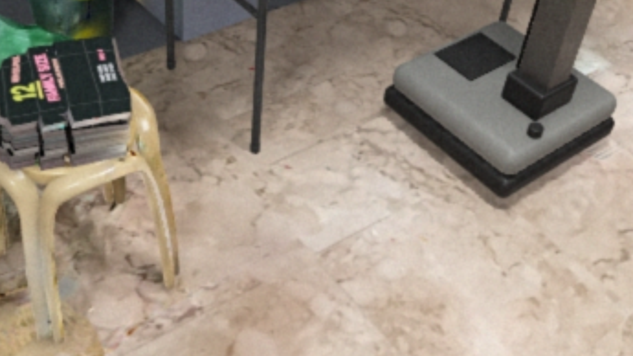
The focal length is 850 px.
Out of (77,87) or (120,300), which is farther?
(120,300)

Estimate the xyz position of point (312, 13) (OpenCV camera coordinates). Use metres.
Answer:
(-0.013, -0.566, 2.891)

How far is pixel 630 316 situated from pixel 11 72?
1.525 metres

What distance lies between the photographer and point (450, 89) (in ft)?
7.719

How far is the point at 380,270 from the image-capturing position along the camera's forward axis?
2.131m

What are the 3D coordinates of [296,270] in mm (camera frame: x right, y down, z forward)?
(-50, 224, 2108)

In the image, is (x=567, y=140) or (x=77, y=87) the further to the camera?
(x=567, y=140)

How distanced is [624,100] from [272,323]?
4.635ft

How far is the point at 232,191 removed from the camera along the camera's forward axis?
2.273 meters

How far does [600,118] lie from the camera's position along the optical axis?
7.814ft

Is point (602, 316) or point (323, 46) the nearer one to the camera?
point (602, 316)

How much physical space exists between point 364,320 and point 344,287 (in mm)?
102

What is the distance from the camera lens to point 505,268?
85.42 inches

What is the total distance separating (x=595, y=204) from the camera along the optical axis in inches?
92.79

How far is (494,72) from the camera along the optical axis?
7.951 ft

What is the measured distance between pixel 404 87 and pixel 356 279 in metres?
0.606

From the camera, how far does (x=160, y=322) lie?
1.971 metres
